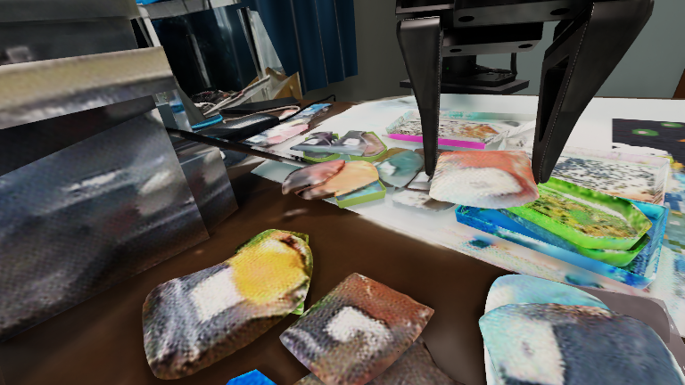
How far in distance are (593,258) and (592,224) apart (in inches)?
0.93

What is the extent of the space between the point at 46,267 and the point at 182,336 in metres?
0.105

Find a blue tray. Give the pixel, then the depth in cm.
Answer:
[643, 265], 16.4 cm

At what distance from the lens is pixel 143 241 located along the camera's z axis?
0.692 feet

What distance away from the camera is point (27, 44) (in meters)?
0.244

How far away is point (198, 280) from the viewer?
18.3 centimetres

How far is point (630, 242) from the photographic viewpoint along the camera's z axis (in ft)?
0.506

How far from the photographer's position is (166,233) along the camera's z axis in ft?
0.720

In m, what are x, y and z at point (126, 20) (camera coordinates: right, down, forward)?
(-0.208, -0.166, 0.288)

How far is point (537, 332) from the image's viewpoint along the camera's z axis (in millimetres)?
127

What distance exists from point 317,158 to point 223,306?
0.198m

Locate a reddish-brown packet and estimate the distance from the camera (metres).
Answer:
[345, 325], 0.150 metres

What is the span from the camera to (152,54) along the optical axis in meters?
0.156

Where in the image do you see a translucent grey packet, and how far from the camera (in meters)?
(350, 145), 0.336 meters

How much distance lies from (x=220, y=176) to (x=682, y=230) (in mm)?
324

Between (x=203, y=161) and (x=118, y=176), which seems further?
(x=203, y=161)

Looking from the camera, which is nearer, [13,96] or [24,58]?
[13,96]

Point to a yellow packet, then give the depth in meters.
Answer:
(239, 293), 0.170 meters

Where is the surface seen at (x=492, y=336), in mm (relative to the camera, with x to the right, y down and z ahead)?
(65, 62, 130)

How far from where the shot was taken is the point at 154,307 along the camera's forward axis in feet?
0.562

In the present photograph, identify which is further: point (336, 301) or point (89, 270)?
point (89, 270)

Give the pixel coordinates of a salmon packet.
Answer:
(458, 173)
